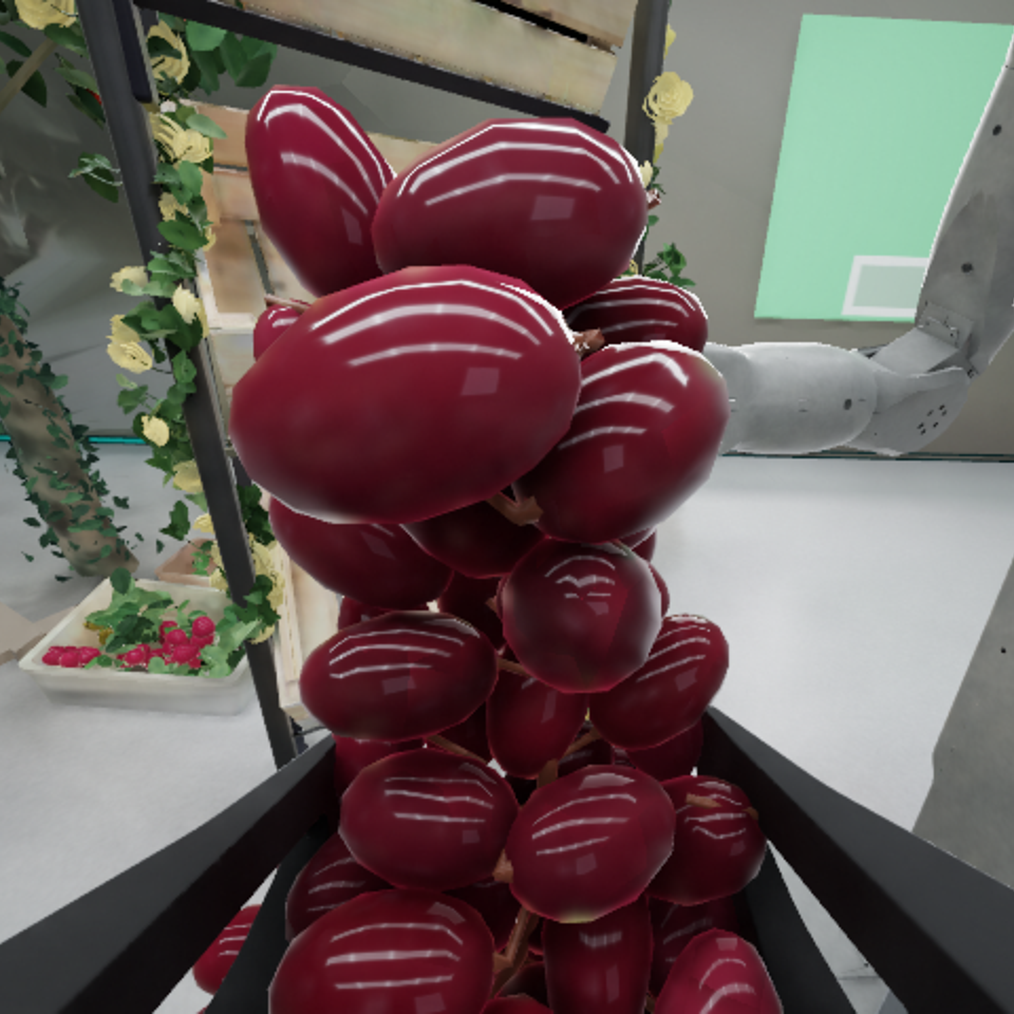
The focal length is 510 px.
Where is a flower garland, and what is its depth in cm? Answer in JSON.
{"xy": [189, 161], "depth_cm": 43.3}
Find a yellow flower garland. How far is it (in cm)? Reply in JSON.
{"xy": [174, 233], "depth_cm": 42.8}
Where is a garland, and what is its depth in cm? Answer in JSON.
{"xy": [674, 96], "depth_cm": 57.1}
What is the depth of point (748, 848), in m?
0.076
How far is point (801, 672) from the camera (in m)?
1.359
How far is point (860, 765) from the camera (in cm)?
109.3
